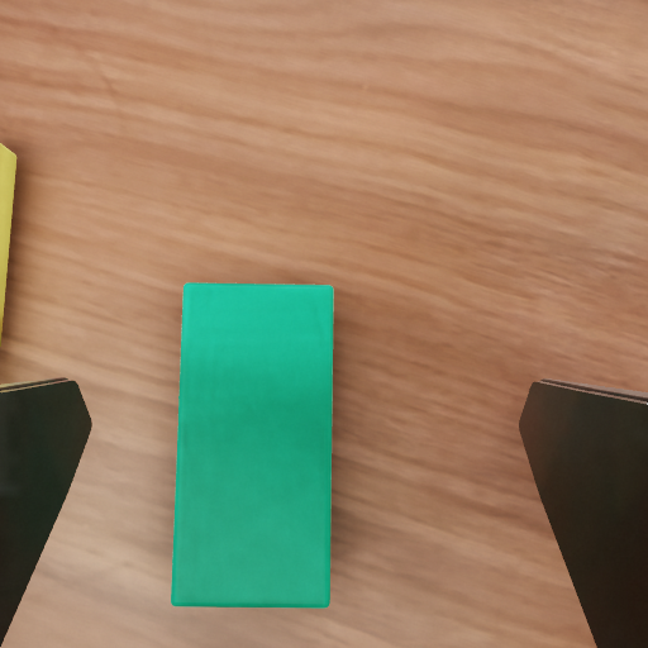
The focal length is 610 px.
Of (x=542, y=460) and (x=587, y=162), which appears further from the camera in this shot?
(x=587, y=162)

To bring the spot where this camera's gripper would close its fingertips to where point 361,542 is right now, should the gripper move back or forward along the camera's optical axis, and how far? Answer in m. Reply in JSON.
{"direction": "forward", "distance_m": 0.038}

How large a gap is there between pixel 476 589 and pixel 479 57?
0.129 meters

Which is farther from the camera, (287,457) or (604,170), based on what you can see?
(604,170)

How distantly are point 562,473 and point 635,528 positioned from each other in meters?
0.019

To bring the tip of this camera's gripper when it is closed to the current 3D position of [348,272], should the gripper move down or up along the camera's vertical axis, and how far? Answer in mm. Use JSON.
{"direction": "up", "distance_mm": 25}

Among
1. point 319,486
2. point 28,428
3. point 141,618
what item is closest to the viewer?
point 28,428

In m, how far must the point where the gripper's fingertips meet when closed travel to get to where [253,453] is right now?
0.018

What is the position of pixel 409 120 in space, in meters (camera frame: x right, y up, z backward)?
(0.021, 0.051, -0.151)

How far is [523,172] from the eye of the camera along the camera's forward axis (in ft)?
0.492

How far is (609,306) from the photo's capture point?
5.78 inches

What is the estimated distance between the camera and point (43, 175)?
14.8 cm

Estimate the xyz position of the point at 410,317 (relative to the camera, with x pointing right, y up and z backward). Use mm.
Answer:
(21, 2, -146)

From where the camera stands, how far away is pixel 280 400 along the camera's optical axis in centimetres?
11.4

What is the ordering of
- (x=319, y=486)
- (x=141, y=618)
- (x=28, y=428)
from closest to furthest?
1. (x=28, y=428)
2. (x=319, y=486)
3. (x=141, y=618)

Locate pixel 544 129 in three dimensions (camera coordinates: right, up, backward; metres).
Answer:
(0.055, 0.048, -0.151)

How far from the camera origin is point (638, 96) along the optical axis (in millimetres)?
152

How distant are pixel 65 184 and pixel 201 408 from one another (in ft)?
0.240

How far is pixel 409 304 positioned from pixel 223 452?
0.194 ft

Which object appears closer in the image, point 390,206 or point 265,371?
point 265,371

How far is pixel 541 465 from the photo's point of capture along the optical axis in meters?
0.095

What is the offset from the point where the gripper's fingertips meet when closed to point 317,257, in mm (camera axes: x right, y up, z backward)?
(2, 29, -45)

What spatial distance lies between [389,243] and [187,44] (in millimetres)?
71

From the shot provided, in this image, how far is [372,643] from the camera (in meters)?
0.138

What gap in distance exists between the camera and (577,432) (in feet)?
0.268

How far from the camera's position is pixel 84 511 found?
140 millimetres

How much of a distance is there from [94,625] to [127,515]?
0.025m
